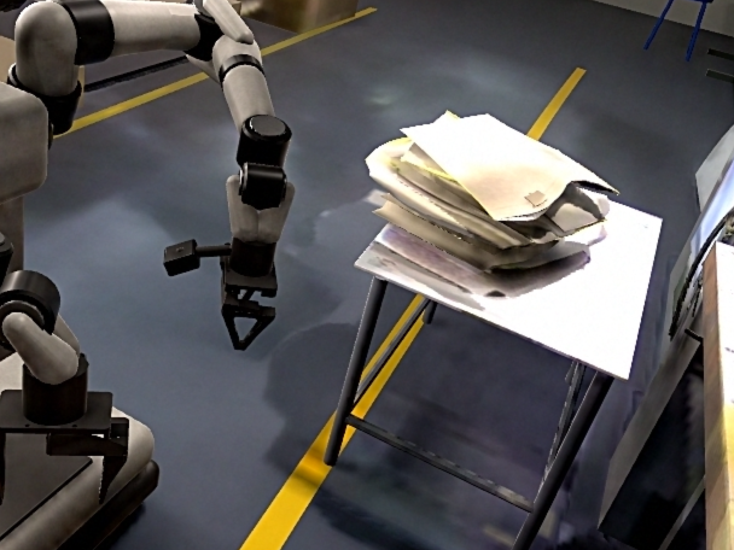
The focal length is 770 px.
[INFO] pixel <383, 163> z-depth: 1.57 m
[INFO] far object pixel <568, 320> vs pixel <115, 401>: pixel <115, 401>
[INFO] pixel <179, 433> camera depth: 1.56 m
